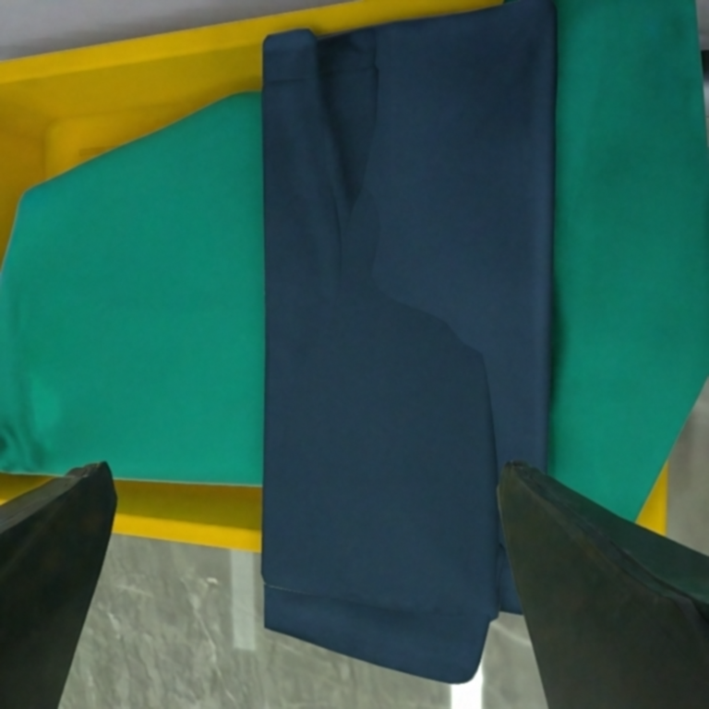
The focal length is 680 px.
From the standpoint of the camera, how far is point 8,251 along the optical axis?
38.4 cm

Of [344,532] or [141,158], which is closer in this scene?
[344,532]

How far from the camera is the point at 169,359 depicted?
34.4cm

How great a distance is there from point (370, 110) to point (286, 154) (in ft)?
0.140

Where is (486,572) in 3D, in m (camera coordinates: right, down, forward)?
(0.053, 0.088, 0.276)

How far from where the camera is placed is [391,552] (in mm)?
290

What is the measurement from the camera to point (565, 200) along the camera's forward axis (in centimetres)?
26.0

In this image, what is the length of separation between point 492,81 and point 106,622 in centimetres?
40.1

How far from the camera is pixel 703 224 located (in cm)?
23.9

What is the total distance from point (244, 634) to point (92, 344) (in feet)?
0.644

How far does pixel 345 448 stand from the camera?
0.300m

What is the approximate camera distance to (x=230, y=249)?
332mm

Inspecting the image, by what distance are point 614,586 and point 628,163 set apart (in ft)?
0.634

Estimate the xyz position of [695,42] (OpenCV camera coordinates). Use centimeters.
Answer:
(11.5, -10.5, 23.1)

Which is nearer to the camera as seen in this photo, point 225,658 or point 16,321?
point 16,321

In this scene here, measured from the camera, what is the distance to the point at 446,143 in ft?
0.902

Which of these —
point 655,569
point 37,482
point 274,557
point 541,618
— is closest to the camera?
point 655,569
